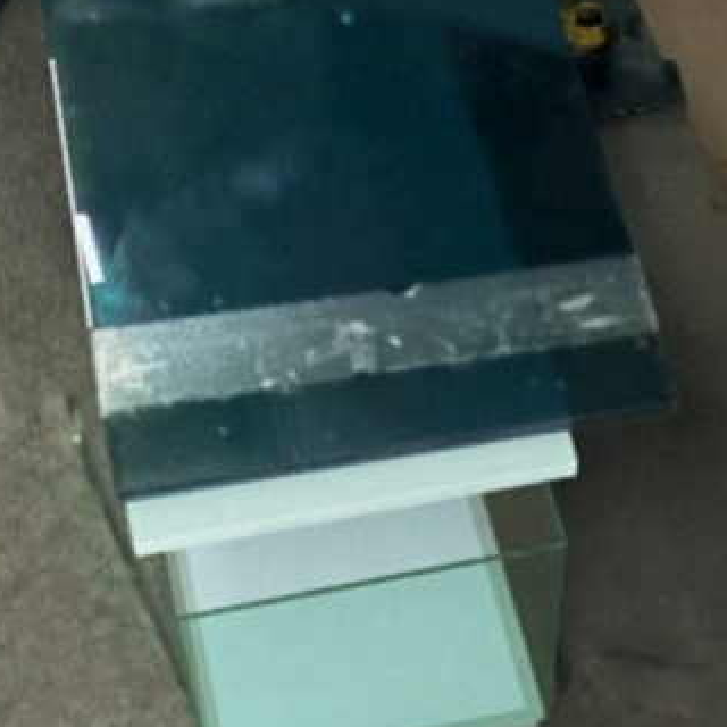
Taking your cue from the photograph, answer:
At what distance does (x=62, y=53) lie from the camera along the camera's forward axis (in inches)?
41.19

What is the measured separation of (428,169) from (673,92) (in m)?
0.336

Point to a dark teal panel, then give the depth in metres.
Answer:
[319, 87], 1.025 metres

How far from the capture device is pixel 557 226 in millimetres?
966

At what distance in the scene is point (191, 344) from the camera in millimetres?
933

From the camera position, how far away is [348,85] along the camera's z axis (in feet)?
3.361

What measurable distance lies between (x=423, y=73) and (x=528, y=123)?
62 mm

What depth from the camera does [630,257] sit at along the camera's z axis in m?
0.953

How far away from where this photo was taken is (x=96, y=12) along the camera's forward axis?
3.485ft

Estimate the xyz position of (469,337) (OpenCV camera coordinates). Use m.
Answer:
(0.048, -0.012, 0.929)

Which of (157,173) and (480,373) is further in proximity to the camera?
(157,173)

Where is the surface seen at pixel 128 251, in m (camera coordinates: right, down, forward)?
(-0.112, -0.054, 0.968)

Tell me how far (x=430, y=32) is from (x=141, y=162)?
6.44 inches

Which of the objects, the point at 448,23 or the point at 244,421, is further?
the point at 448,23

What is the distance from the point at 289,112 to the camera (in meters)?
1.016

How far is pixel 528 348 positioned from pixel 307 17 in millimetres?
238

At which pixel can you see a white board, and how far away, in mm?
(405, 482), 896 mm

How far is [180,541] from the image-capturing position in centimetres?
88.7

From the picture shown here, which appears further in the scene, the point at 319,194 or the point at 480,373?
the point at 319,194
